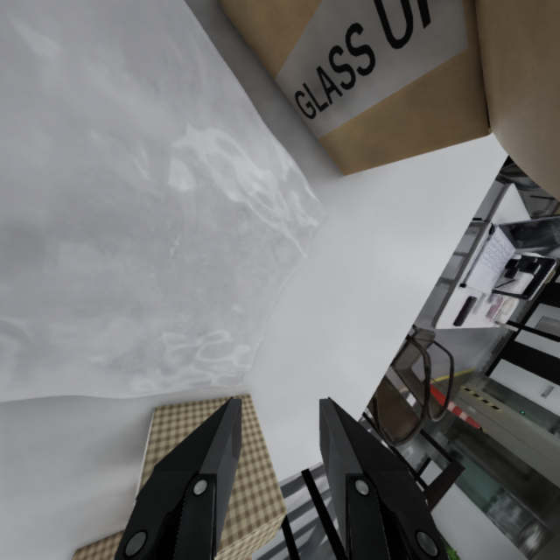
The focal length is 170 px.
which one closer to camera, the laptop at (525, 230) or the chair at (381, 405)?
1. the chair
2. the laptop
2.

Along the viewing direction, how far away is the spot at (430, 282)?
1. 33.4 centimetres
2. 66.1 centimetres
1.

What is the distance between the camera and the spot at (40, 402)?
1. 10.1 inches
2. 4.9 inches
2.

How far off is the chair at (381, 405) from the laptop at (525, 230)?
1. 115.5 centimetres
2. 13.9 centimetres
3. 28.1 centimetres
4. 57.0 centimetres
1.

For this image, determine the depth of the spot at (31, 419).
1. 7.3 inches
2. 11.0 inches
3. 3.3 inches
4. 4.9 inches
4.

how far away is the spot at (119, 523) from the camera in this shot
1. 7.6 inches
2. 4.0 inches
1.

